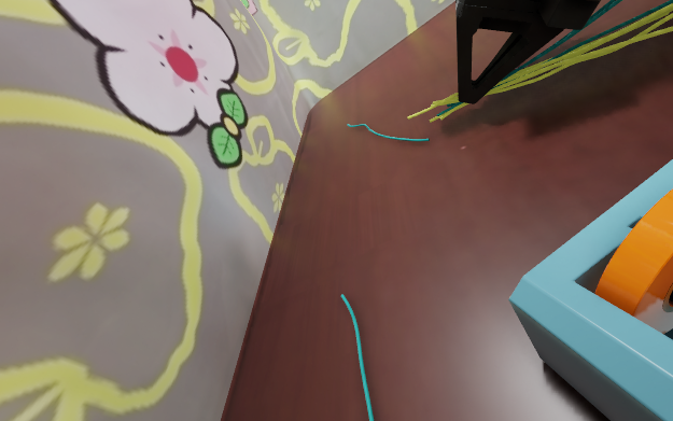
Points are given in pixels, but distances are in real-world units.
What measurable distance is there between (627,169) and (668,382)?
0.14 metres

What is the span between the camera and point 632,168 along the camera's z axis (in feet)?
0.48

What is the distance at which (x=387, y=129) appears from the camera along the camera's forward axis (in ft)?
1.12

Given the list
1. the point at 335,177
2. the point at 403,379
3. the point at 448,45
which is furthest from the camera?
the point at 448,45

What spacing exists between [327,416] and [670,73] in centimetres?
28.7

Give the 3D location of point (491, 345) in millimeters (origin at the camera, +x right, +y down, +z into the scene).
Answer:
(75, 65, 136)

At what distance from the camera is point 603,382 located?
0.07 metres

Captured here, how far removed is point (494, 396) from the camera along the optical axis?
123mm

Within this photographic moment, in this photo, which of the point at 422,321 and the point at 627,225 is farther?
the point at 422,321

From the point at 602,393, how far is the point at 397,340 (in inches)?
3.79

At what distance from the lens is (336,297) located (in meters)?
0.22

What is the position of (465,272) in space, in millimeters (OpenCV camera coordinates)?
(77, 37, 167)

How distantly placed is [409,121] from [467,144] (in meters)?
0.10

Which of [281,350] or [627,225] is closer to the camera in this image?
[627,225]

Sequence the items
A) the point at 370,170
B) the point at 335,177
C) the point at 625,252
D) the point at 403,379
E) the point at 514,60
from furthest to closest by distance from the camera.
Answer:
the point at 335,177 > the point at 370,170 > the point at 514,60 > the point at 403,379 > the point at 625,252

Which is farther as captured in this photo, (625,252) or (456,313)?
(456,313)

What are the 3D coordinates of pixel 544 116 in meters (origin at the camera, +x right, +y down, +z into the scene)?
(0.152, -0.069, 0.206)

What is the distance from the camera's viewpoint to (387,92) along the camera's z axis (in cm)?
41.5

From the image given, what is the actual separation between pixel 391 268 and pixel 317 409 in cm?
9.9

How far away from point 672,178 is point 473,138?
15.9 centimetres

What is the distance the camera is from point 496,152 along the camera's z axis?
0.694ft

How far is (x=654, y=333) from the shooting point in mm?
65

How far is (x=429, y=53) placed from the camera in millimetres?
411
